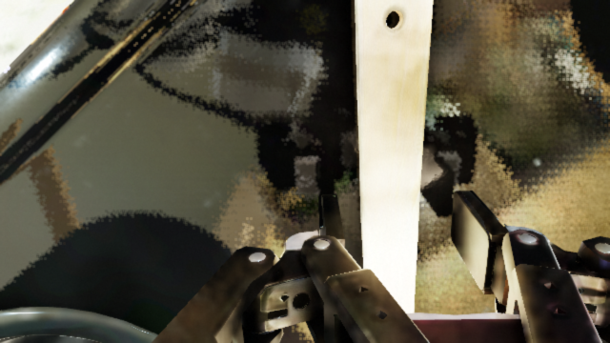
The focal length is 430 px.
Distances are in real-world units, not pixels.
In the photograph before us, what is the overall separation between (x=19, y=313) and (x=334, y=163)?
160mm

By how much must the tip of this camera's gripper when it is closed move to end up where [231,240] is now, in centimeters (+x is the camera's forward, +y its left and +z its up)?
(1.3, 6.7, -1.3)

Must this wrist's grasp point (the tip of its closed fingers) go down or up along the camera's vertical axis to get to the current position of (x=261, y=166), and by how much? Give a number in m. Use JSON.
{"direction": "up", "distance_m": 0.019}

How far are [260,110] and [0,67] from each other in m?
0.17

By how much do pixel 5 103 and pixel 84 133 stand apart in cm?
2.9

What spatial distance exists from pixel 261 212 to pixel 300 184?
0.02 meters

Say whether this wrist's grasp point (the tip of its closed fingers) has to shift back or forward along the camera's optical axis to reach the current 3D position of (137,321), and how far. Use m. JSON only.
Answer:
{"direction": "forward", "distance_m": 0.029}

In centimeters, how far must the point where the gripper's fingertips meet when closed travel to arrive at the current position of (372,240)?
1.4

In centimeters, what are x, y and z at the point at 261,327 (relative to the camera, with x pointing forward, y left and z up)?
(12.1, 1.2, -4.4)

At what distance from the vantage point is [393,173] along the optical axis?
0.17 meters

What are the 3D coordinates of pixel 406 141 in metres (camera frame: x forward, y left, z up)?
(0.161, -0.038, 0.011)

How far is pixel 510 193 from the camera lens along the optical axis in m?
0.18

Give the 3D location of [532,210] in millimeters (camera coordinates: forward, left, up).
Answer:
(178, -94, -16)

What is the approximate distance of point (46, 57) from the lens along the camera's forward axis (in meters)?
0.16

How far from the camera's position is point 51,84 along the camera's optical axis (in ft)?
0.52

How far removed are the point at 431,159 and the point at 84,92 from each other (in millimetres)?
136

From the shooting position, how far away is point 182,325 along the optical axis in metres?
0.09

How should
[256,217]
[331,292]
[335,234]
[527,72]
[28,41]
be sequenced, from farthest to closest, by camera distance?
[28,41] → [256,217] → [527,72] → [335,234] → [331,292]

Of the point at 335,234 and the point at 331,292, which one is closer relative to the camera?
the point at 331,292

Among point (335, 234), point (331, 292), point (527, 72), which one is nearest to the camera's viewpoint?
point (331, 292)

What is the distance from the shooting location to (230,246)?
0.19 metres

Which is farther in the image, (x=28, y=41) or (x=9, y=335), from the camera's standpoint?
(x=28, y=41)

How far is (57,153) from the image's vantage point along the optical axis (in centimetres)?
17.4

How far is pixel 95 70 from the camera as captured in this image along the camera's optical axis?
0.16m

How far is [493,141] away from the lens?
169 mm

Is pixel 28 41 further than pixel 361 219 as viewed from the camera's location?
Yes

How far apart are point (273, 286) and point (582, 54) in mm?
138
